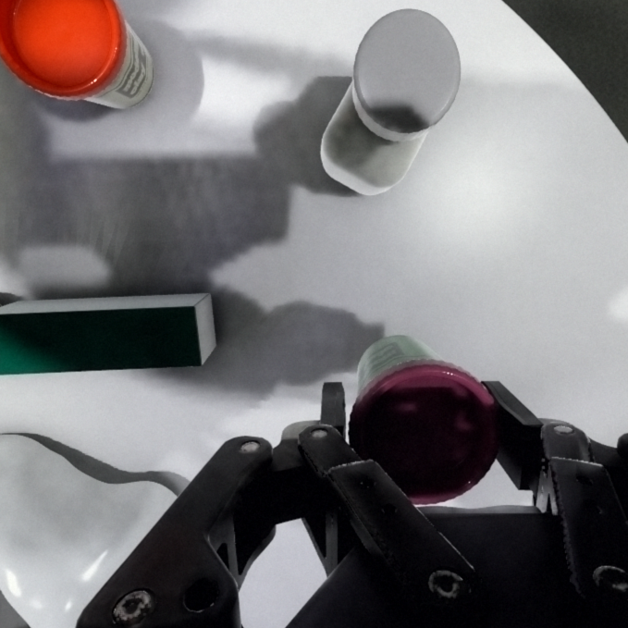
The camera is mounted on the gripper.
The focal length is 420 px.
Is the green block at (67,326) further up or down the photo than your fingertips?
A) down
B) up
B) up
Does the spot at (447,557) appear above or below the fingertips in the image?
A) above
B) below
B) below
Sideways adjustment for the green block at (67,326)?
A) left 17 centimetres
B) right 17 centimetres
A) left 17 centimetres
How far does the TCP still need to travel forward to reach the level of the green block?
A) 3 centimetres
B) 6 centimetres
B) 6 centimetres
